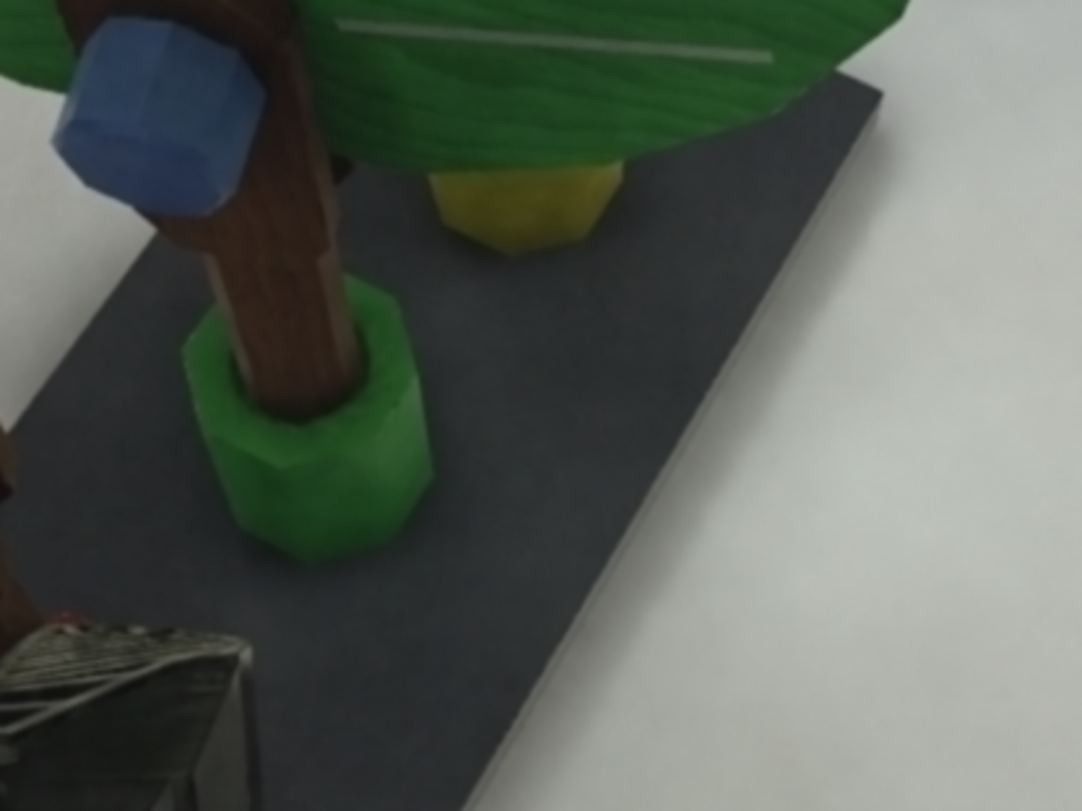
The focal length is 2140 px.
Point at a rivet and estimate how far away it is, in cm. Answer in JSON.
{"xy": [167, 141], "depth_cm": 21.6}
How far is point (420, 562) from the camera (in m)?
0.342
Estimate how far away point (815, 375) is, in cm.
37.1
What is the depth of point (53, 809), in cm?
18.4
